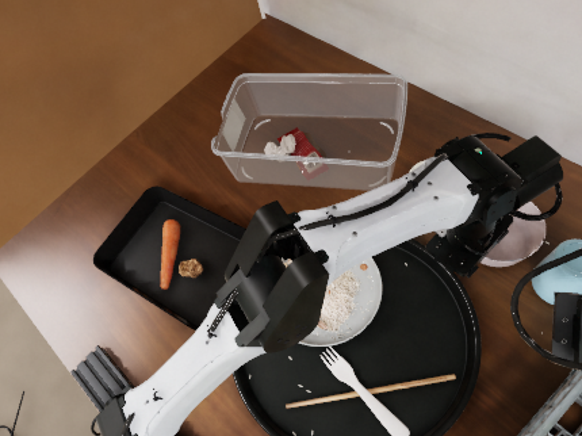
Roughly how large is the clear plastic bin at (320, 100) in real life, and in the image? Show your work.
Real size ≈ 32.8 cm
Opposite edges: (220, 128), (401, 133)
Size in pixels = √((401 − 220)² + (133 − 128)²) = 181 px
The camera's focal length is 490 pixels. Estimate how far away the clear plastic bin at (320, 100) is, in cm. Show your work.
Distance = focal length × real size ÷ size in pixels = 490 × 32.8 ÷ 181 = 88.8 cm
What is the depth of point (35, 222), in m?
0.981
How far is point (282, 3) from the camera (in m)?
1.048
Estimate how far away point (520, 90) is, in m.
0.756
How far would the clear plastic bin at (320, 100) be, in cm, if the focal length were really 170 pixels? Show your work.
Distance = focal length × real size ÷ size in pixels = 170 × 32.8 ÷ 181 = 30.8 cm
